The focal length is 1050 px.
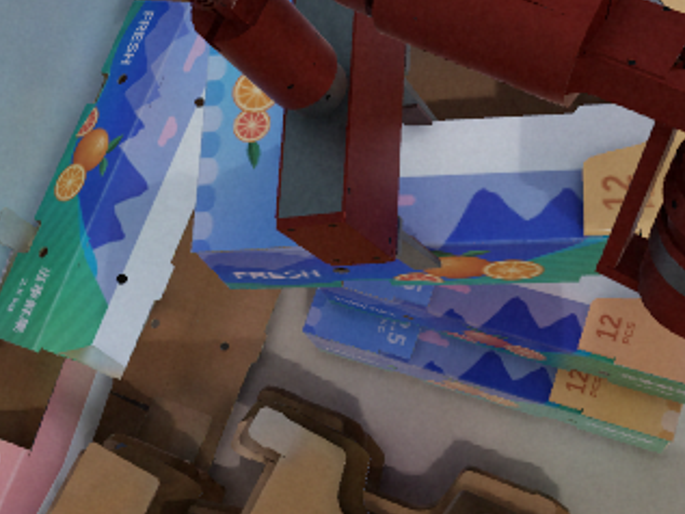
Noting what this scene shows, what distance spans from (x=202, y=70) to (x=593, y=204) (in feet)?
1.71

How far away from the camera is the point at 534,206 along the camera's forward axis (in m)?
0.71

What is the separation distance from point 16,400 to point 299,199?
2.259ft

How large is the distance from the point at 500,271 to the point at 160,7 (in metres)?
0.55

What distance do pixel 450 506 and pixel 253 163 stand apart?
46.9 cm

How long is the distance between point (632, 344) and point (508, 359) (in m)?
0.15

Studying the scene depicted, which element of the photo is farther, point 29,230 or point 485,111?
point 29,230

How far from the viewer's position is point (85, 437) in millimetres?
1128

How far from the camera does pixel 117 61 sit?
1.12 m

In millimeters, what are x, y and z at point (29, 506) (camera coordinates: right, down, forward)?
(-326, 260, 1079)

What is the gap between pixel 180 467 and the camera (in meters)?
1.14

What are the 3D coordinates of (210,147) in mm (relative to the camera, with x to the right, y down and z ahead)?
(-96, -80, 769)

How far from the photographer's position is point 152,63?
1089mm

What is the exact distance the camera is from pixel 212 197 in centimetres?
75.6

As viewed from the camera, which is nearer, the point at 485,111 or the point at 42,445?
the point at 485,111

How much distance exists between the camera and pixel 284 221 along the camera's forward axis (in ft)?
1.90

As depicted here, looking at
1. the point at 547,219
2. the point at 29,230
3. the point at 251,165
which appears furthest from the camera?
the point at 29,230

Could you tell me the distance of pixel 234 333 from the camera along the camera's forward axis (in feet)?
4.14

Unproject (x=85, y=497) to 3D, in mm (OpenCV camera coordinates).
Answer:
(-258, 242, 1045)

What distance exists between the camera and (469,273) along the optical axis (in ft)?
2.52

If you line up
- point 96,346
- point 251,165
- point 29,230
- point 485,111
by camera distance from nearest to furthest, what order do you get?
point 251,165 < point 485,111 < point 96,346 < point 29,230

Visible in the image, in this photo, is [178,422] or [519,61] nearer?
[519,61]

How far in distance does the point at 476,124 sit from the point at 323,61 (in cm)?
20.7
